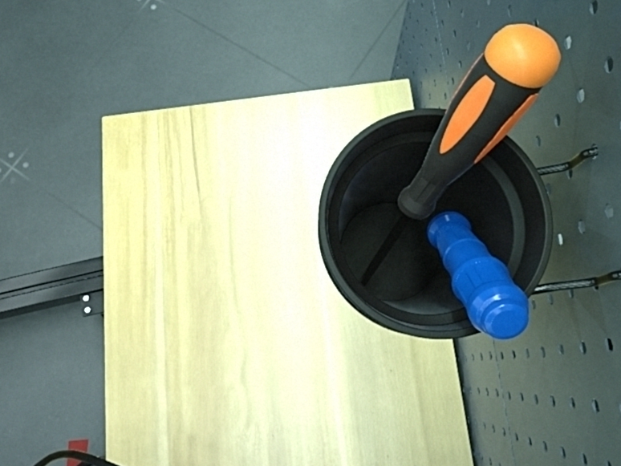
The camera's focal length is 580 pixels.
depth to the spot at pixel <209, 202>:
53.7 centimeters
camera depth of the spot at pixel <82, 343>:
112.8 centimeters
the spot at pixel <169, 291> observed depth:
51.9 centimeters
depth at the spot at pixel <507, 409>:
39.2 centimeters
the spot at pixel <82, 343> / the spot at pixel <328, 288> distance:
78.3 centimeters
the spot at pixel <328, 288> rearward offset from the spot at pixel <533, 47>:
32.4 centimeters
